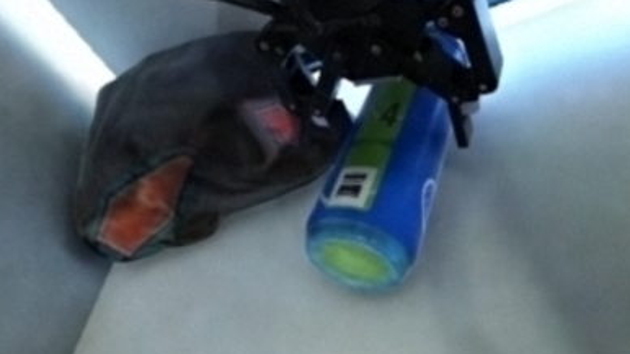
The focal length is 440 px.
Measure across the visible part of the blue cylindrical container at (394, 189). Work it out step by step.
Actual size ≈ 6.7 cm
Edges: (334, 162), (430, 206)
Size in pixels = sqrt((430 - 334)^2 + (206 - 162)^2) = 106 px
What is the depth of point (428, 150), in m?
0.286
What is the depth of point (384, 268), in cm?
25.8
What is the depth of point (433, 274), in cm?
28.1
